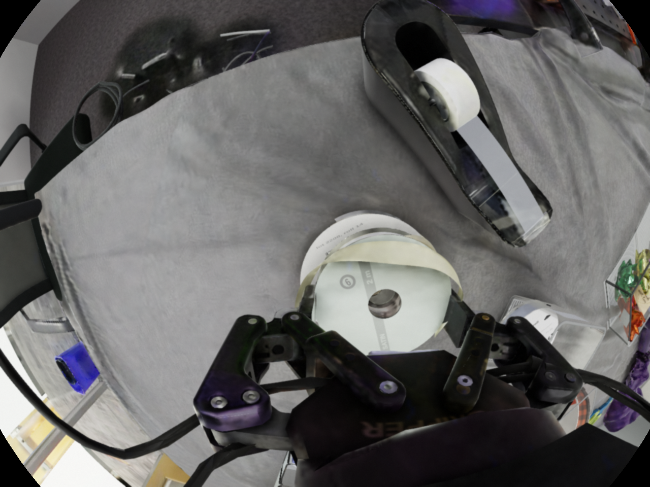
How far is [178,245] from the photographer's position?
0.653ft

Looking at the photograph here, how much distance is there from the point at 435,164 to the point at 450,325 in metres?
0.100

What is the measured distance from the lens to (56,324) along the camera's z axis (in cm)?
40.9

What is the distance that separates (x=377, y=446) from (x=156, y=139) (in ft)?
0.801

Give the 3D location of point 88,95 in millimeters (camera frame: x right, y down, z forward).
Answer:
(-401, -251, 251)

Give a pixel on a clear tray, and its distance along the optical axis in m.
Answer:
(610, 284), 0.179 m

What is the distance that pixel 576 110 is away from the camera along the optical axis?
14.5cm

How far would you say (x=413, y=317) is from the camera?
145 millimetres

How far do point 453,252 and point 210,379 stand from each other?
19.0cm

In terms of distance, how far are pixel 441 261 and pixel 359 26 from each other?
1.023 meters

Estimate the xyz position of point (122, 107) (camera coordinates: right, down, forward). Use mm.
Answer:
(-310, -207, 269)

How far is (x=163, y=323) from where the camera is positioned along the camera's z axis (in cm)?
22.2

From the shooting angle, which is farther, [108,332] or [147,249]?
[108,332]

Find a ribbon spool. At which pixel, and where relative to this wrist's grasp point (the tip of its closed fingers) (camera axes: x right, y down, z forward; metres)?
(354,282), offset (-0.020, -0.012, -0.026)

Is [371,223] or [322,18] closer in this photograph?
[371,223]

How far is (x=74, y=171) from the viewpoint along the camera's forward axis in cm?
18.5

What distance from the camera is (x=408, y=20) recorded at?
0.314 ft

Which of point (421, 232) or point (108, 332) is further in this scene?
point (108, 332)

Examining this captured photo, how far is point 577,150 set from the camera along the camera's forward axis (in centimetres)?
16.1

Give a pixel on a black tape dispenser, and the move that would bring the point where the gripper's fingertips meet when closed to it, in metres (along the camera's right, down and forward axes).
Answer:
(389, 74), offset (-0.003, -0.120, -0.059)
